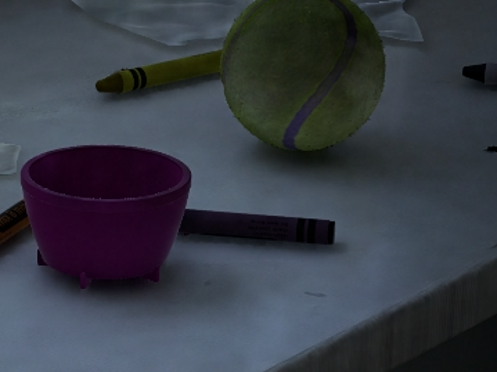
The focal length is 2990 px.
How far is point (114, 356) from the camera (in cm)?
98.5
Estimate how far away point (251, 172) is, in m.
1.153
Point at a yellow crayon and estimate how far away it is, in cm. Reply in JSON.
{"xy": [129, 82], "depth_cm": 123.7}
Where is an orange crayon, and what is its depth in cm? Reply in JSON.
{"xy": [18, 216], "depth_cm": 108.3}
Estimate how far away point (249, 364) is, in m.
0.980
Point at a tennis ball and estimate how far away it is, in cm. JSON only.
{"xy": [276, 58], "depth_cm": 113.9}
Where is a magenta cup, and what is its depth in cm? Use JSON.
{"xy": [101, 217], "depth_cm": 101.9}
